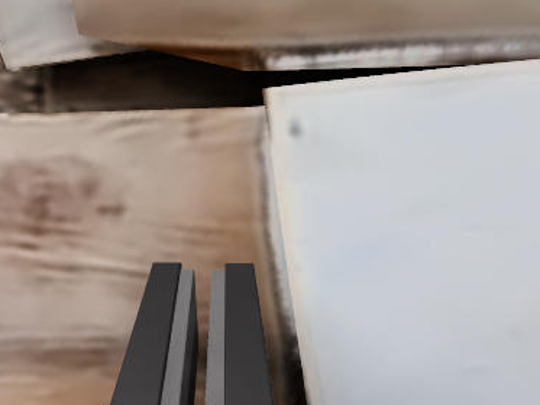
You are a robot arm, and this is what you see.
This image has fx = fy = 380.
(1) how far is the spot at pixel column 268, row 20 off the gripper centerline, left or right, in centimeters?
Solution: Right 1.6 centimeters
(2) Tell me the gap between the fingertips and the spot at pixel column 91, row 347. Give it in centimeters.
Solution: Around 4.1 centimeters
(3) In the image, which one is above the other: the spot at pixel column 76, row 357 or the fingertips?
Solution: The fingertips
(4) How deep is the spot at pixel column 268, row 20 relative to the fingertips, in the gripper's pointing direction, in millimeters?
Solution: Around 42 millimeters
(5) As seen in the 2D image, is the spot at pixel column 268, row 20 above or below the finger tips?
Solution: Above
